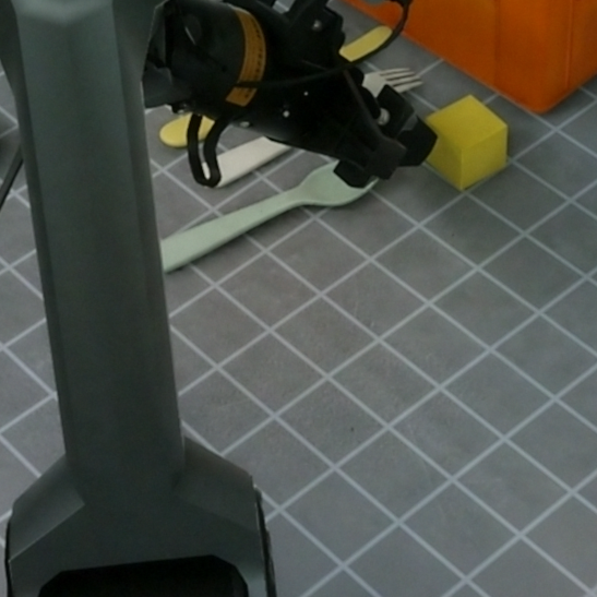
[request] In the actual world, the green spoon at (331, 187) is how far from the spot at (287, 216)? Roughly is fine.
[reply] The vector from the green spoon at (331, 187) to the spot at (287, 216) has a length of 3cm.
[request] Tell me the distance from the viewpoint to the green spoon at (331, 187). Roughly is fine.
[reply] The camera sees the green spoon at (331, 187) at a depth of 112cm.
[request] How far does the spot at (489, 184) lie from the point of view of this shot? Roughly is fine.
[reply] From the lens, the spot at (489, 184) is about 113cm away.
